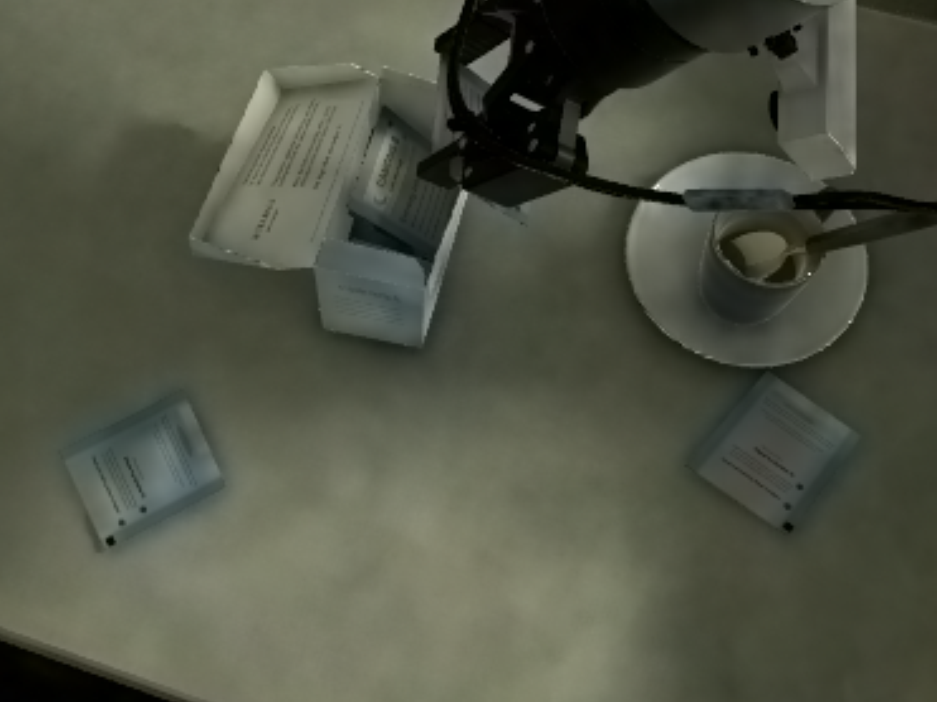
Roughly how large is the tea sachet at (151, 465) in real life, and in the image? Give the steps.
Actual size ≈ 8.1 cm
Endpoints: (80, 501), (204, 439)
Apparent size = sqrt((204 - 80)^2 + (501 - 439)^2) = 139 px
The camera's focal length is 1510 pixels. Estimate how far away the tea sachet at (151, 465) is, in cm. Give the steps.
Distance = focal length * actual size / apparent size = 1510 * 8.1 / 139 = 88.0 cm
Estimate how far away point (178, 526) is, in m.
0.88
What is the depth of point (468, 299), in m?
0.92
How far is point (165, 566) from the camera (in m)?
0.87
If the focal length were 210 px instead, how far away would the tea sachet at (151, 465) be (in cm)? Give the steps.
Distance = focal length * actual size / apparent size = 210 * 8.1 / 139 = 12.2 cm
